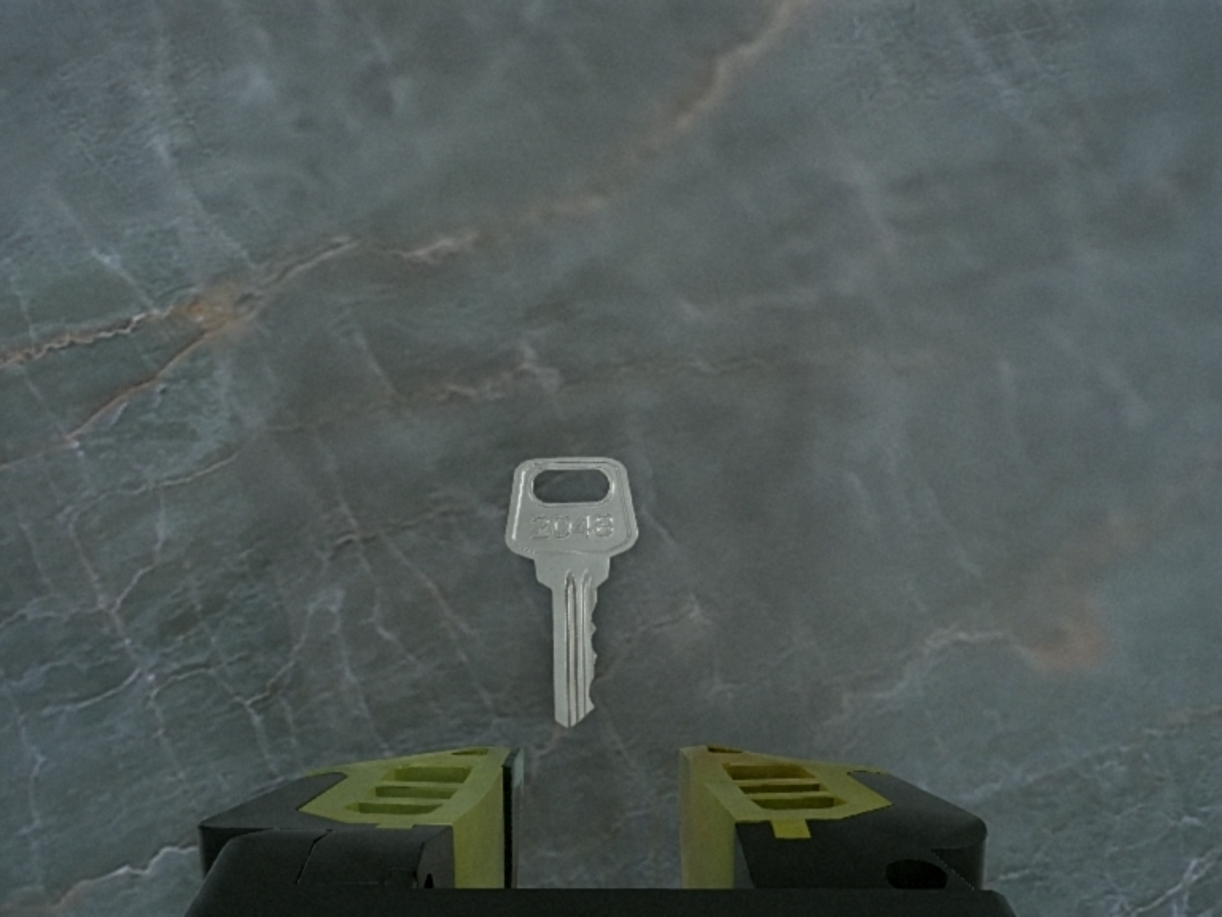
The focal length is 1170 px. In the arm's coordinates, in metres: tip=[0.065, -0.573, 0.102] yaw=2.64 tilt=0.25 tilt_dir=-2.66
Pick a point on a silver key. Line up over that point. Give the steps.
Silver key: at (583, 548)
Going straight down, the gripper lands at: (570, 728)
Offset right in the image ~ 0.003 m
Offset up in the image ~ 0.035 m
Image right, in the arm's axes = (cos(yaw), sin(yaw)) = (cos(2.64), sin(2.64)) = (-0.877, 0.481)
Image up, in the arm's axes = (-sin(yaw), cos(yaw)) = (-0.481, -0.877)
Move = offset right * image right + offset up * image up = 0.003 * (-0.877, 0.481) + 0.035 * (-0.481, -0.877) = (-0.019, -0.029) m
New position = tip + move = (0.065, -0.573) + (-0.019, -0.029) = (0.046, -0.602) m
Distance to move = sqrt((-0.019)**2 + (-0.029)**2) = 0.035 m
Lined up before moving (within 0.02 m)? 0.035 >= 0.02, so no
